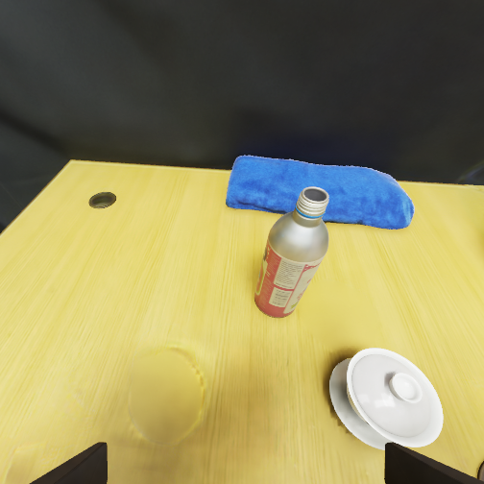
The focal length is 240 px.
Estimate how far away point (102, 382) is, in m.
0.299
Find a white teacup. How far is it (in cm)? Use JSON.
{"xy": [415, 441], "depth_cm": 21.7}
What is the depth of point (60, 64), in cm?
43.6
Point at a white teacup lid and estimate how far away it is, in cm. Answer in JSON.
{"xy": [397, 387], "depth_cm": 22.7}
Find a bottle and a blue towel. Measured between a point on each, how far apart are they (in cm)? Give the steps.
Bottle: at (275, 298), depth ≈ 31.2 cm
Blue towel: at (357, 198), depth ≈ 47.6 cm
Difference across the image ≈ 26.9 cm
Depth difference = 47.6 - 31.2 = 16.4 cm
Straight-line distance = √(difference across the image² + depth difference²) = √(26.9² + 16.4²) = 31.5 cm
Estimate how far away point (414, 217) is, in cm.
49.3
